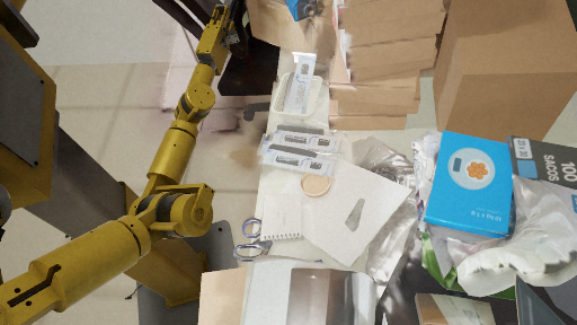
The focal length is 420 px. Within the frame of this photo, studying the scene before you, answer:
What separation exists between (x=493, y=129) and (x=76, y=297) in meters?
0.943

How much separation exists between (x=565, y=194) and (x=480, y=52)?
0.337 meters

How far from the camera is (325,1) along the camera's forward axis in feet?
4.068

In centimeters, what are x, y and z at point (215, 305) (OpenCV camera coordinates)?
(-17.8, 34.9, 102.7)

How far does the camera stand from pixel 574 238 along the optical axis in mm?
683

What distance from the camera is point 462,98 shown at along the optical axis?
3.060ft

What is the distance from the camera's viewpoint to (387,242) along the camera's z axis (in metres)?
0.935

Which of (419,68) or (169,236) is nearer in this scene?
(169,236)

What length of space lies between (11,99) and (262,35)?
2.665ft

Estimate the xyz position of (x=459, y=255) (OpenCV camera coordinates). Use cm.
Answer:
(31.5, 17.2, 77.4)

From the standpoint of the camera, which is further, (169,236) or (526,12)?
(526,12)

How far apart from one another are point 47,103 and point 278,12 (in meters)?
0.691

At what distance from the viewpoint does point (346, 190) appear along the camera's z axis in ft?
3.460

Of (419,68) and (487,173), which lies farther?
(419,68)

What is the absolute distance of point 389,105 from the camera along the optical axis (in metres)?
1.086

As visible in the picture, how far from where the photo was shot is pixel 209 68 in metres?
0.991

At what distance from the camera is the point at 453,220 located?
0.783 m
